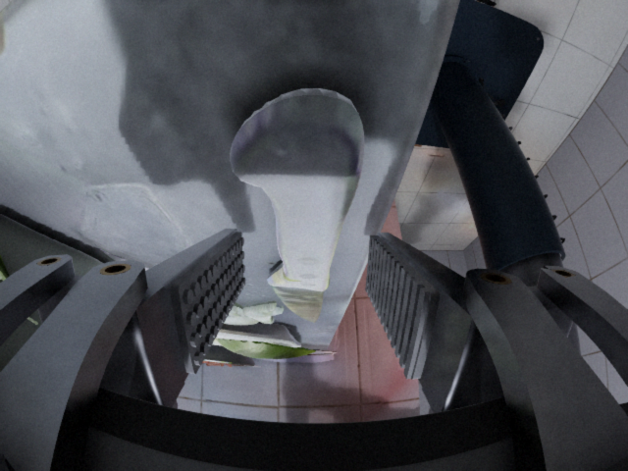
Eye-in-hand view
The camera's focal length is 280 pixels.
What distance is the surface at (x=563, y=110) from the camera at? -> 33.8 inches
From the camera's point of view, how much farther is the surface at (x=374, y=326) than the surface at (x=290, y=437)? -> 32.9 inches
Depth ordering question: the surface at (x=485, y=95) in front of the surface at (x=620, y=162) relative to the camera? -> yes
